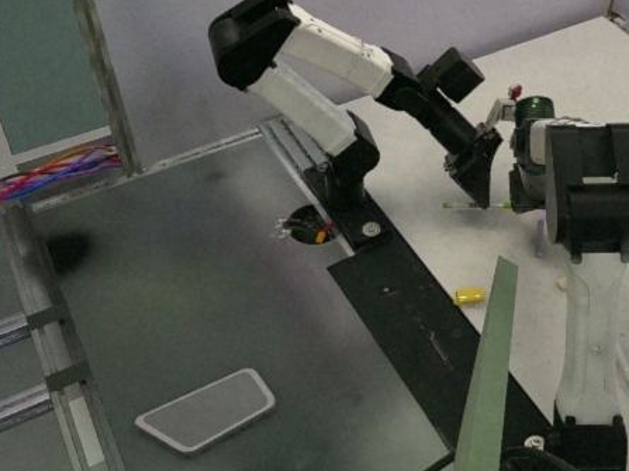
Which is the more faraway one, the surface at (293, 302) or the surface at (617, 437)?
the surface at (293, 302)

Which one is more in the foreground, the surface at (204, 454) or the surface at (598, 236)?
the surface at (598, 236)

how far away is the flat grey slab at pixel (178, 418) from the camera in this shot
approximately 3.8 ft

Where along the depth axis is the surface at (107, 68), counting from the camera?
approximately 4.5 ft

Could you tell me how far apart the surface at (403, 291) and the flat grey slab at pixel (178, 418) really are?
approximately 1.2 ft

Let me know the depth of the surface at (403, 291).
approximately 4.2 ft

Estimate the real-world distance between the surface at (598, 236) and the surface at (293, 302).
approximately 1.8 ft

